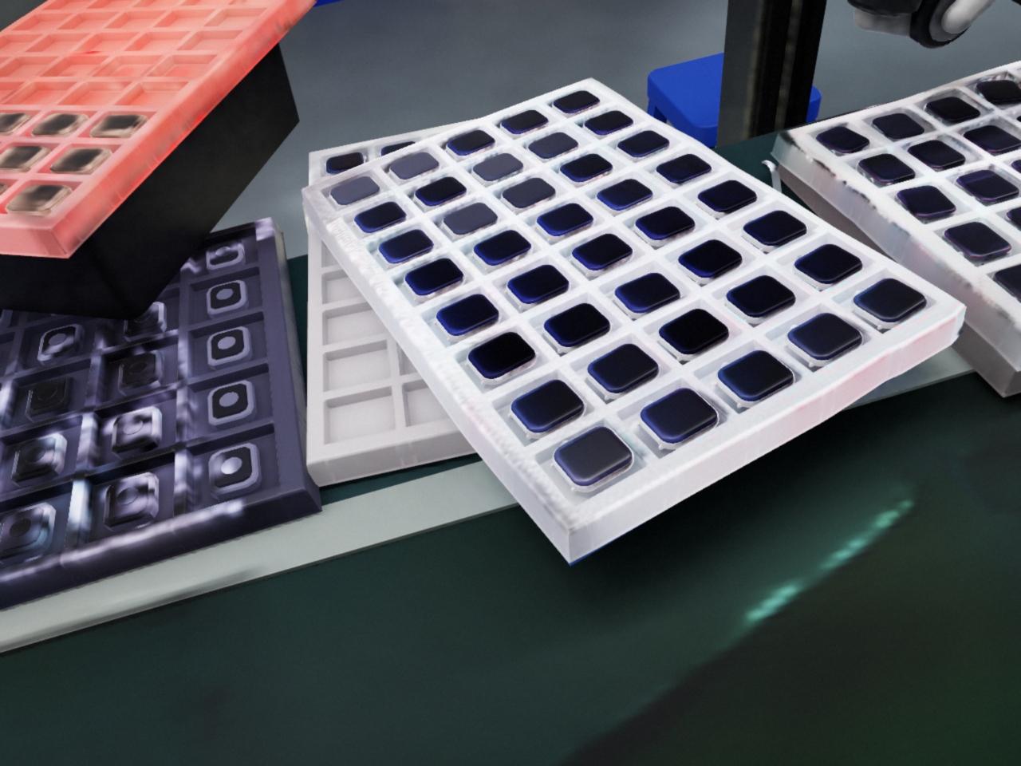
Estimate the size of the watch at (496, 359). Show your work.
True span ~ 4.4 cm
Opposite edges: (474, 371), (528, 343)
Span in pixels = sqrt((528 - 474)**2 + (371 - 343)**2) = 61 px
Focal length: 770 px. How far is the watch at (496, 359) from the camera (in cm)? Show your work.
Depth = focal length * true span / span in pixels = 770 * 4.4 / 61 = 55.5 cm
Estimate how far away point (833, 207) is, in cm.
71.2
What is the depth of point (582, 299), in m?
0.588
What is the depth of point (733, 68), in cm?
118.9
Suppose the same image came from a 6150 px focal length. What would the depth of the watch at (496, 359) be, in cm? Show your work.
Depth = focal length * true span / span in pixels = 6150 * 4.4 / 61 = 443.6 cm
